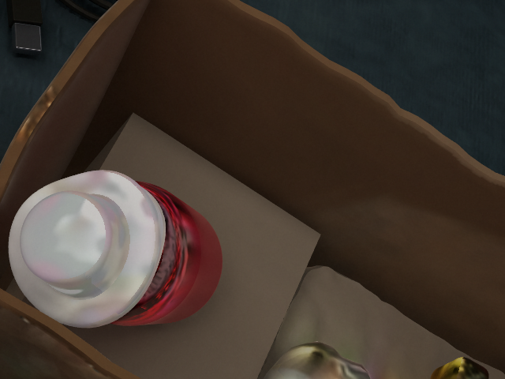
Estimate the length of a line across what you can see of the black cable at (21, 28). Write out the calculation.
Actual span ≈ 1.2 cm
Opposite edges: (10, 28), (40, 28)
Span in pixels = 40 - 10 = 30 px
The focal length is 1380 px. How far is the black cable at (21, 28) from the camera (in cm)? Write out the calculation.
Depth = focal length · actual span / span in pixels = 1380 · 1.2 / 30 = 55.2 cm
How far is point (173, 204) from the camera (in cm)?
39.6
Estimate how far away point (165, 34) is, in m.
0.446
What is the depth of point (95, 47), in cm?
39.5
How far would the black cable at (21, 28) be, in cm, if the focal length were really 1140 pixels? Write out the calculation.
Depth = focal length · actual span / span in pixels = 1140 · 1.2 / 30 = 45.6 cm
